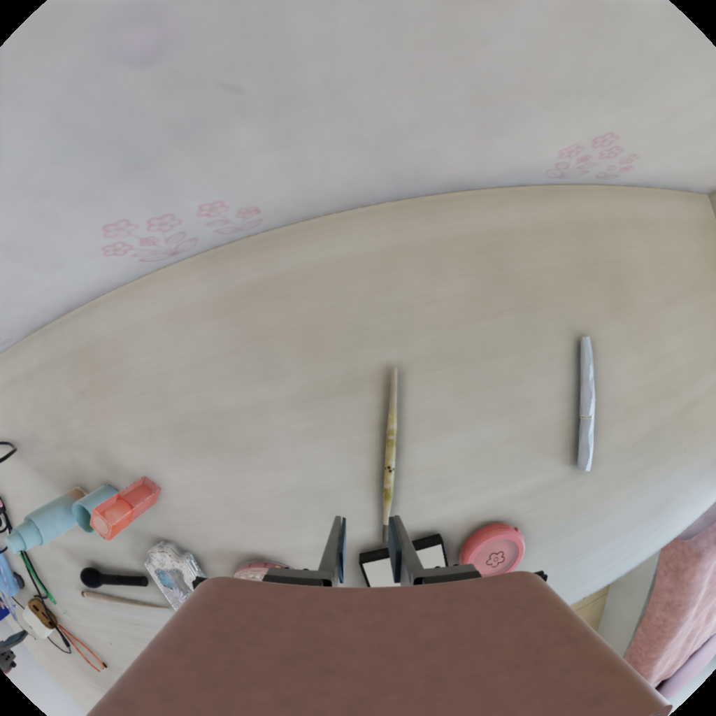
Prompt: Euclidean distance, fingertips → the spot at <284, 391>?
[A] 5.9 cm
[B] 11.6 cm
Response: [B] 11.6 cm

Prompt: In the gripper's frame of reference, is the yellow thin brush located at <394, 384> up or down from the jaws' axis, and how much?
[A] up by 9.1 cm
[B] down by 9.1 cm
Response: [A] up by 9.1 cm

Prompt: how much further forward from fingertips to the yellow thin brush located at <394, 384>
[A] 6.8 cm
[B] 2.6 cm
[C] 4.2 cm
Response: [C] 4.2 cm

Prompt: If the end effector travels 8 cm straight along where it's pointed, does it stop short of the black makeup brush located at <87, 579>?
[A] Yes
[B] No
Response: [B] No

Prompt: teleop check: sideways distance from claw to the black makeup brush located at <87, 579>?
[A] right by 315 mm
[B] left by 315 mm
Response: [B] left by 315 mm

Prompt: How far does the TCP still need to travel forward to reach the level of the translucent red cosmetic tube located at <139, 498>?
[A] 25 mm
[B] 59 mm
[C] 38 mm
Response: [A] 25 mm

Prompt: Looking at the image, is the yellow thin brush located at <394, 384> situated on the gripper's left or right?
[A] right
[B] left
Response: [A] right

